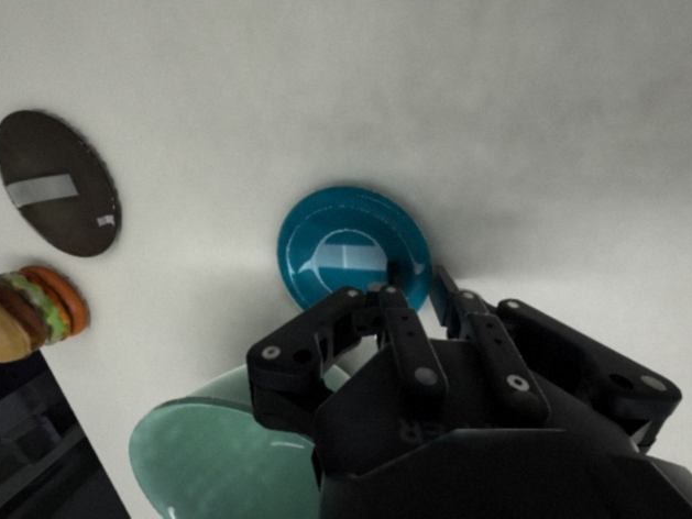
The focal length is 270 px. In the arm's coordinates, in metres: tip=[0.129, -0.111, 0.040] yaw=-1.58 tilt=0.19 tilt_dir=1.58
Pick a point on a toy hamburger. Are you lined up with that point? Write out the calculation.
Toy hamburger: at (12, 313)
Spot straight below the gripper: (413, 274)
Gap right in the image ≈ -0.315 m
Gap up in the image ≈ -0.070 m
Image right, in the arm's axes = (cos(yaw), sin(yaw)) = (cos(-1.58), sin(-1.58)) = (-0.009, -1.000)
Image up, in the arm's axes = (-sin(yaw), cos(yaw)) = (1.000, -0.009)
Move = gap right * image right + gap up * image up = -0.315 * (-0.009, -1.000) + (-0.070) * (1.000, -0.009) = (-0.067, 0.316) m
New position = tip + move = (0.129, -0.111) + (-0.067, 0.316) = (0.062, 0.205) m
Length of the move = sqrt((-0.067)^2 + 0.316^2) = 0.323 m
Lined up (within 0.02 m)? 0.323 >= 0.02, so no
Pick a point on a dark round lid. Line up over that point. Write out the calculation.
Dark round lid: at (34, 148)
Spot straight below the gripper: (413, 274)
Gap right in the image ≈ -0.283 m
Gap up in the image ≈ 0.059 m
Image right, in the arm's axes = (cos(yaw), sin(yaw)) = (cos(-1.58), sin(-1.58)) = (-0.009, -1.000)
Image up, in the arm's axes = (-sin(yaw), cos(yaw)) = (1.000, -0.009)
Move = gap right * image right + gap up * image up = -0.283 * (-0.009, -1.000) + 0.059 * (1.000, -0.009) = (0.062, 0.282) m
New position = tip + move = (0.129, -0.111) + (0.062, 0.282) = (0.191, 0.171) m
Length of the move = sqrt(0.062^2 + 0.282^2) = 0.289 m
Lined up already (within 0.02 m)? 0.289 >= 0.02, so no
